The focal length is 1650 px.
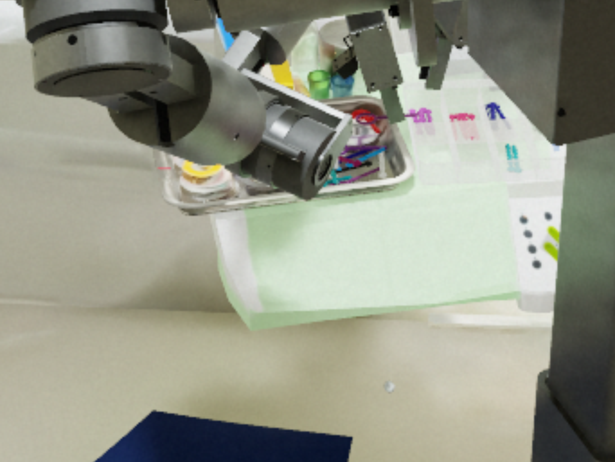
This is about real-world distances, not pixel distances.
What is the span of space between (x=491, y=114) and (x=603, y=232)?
0.664 metres

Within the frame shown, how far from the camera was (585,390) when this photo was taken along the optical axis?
1633 millimetres

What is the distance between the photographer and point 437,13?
1.934 metres

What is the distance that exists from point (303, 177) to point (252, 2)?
1.230 ft

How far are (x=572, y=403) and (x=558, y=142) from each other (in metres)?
0.409

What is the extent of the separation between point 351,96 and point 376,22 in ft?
1.067

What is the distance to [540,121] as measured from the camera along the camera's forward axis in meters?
1.363

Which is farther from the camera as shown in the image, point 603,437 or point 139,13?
point 603,437

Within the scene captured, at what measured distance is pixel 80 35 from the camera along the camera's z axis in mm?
1254

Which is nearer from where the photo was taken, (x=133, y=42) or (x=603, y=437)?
(x=133, y=42)

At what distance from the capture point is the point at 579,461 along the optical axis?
1.662 m

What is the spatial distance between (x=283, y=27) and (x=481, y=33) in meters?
0.323

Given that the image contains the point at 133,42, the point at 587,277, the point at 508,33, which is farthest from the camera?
the point at 587,277

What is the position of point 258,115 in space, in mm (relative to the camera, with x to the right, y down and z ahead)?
(-46, -107, 1532)

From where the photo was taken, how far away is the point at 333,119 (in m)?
1.667

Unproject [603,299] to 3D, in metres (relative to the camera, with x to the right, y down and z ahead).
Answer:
(0.278, 0.064, 1.546)

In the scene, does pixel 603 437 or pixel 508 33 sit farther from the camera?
pixel 603 437

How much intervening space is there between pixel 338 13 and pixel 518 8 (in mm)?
160

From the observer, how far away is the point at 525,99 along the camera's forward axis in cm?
138.1

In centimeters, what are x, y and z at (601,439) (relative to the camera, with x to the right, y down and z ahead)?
(28.9, 20.5, 162.4)

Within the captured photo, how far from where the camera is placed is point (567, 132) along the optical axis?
4.416 ft

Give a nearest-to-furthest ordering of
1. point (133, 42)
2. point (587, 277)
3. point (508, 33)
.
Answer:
1. point (133, 42)
2. point (508, 33)
3. point (587, 277)

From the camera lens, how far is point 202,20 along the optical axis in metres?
1.292
